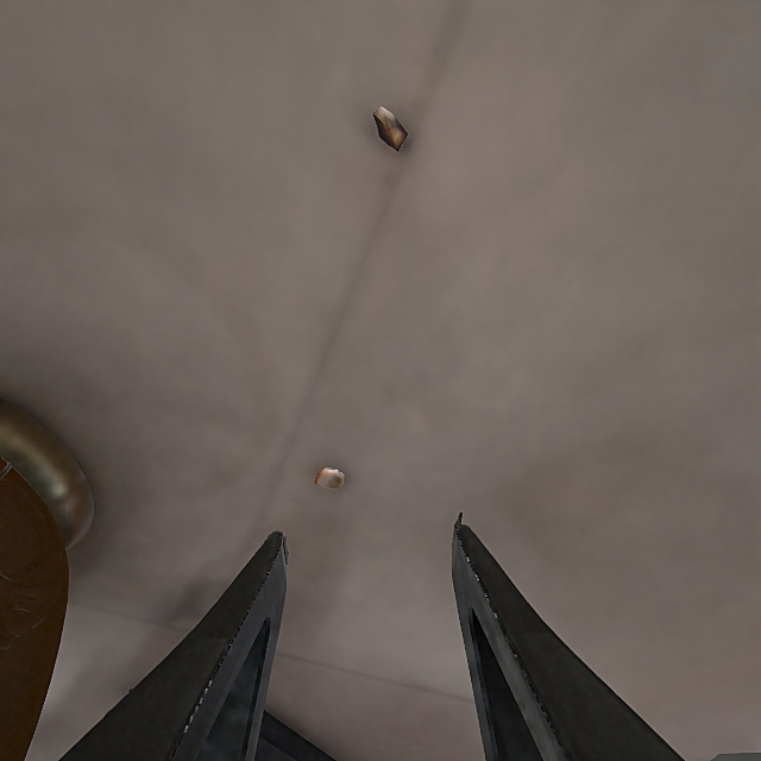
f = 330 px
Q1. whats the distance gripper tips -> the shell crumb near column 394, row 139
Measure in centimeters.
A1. Around 11 cm.

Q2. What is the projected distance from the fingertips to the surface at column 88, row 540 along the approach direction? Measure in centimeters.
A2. Around 4 cm.

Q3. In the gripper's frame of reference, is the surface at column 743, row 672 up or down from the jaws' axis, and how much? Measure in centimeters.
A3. 15 cm down.

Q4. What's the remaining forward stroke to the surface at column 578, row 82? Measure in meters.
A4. Around 0.04 m.

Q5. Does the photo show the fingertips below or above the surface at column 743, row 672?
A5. Above.

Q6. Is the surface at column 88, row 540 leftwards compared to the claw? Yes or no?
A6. Yes.

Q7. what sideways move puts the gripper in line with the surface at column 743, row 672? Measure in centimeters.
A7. 21 cm right.

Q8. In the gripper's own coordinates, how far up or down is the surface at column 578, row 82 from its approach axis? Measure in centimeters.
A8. 11 cm up.

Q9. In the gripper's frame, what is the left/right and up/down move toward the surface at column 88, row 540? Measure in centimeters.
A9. 13 cm left and 5 cm down.

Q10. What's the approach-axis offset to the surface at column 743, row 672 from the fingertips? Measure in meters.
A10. Around 0.02 m.

